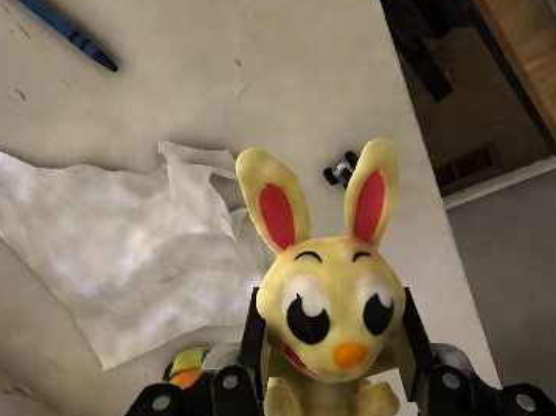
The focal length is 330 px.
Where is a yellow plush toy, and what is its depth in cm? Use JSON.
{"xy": [325, 334], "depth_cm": 10.6}
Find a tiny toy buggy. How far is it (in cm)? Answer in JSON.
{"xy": [353, 157], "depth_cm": 20.7}
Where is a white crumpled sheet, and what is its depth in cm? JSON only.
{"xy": [152, 228], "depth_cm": 22.0}
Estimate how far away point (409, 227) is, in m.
0.25
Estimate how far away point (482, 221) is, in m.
1.24
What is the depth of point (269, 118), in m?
0.21
